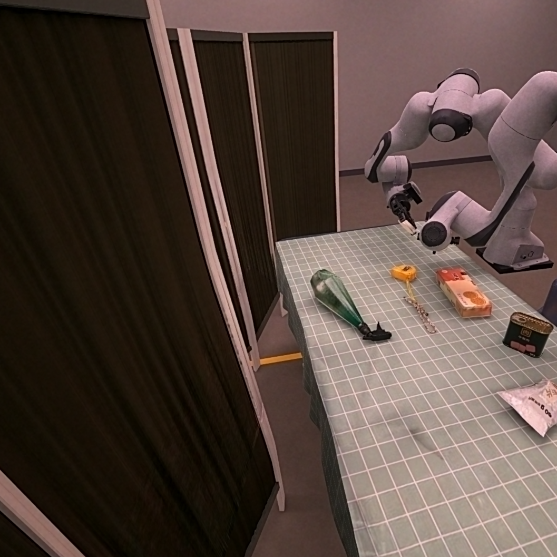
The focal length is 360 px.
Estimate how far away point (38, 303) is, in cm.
41.2
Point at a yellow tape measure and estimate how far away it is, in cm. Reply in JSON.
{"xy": [409, 274], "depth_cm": 124.3}
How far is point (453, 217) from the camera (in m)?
0.988
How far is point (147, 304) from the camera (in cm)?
58.5
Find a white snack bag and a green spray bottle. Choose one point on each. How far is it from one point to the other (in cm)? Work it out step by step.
White snack bag: pixel (543, 409), depth ~ 75.8 cm
Green spray bottle: pixel (335, 290), depth ~ 109.3 cm
Gap across the image ~ 49.5 cm
Depth gap = 109.3 - 75.8 = 33.5 cm
Straight-line distance = sqrt(gap across the image**2 + depth gap**2) = sqrt(49.5**2 + 33.5**2) = 59.8 cm
